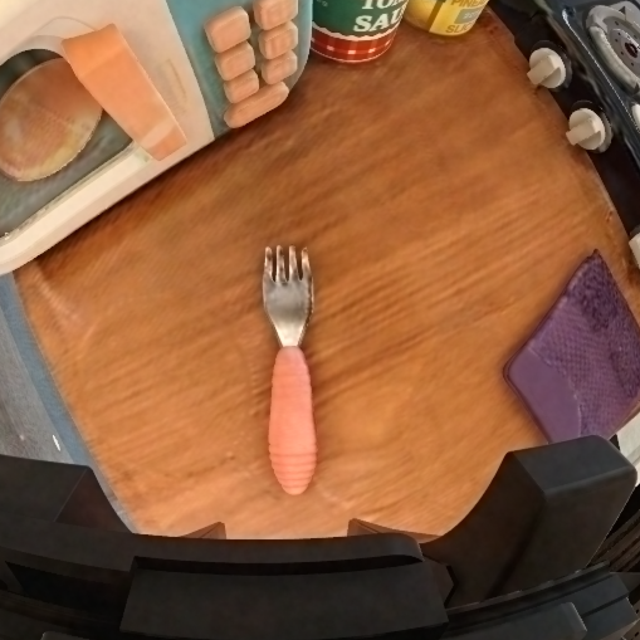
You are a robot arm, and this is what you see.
| claw alignment to the fork | 0.004 m to the right, 0.012 m up |
| the purple cloth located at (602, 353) approach depth from the jaw tips | 0.073 m |
| Fingers up or down in cam image for the purple cloth | up |
| the fork along-axis offset from fingertips | 0.068 m |
| the stove knob located at (579, 133) sideways correction | 0.195 m to the right |
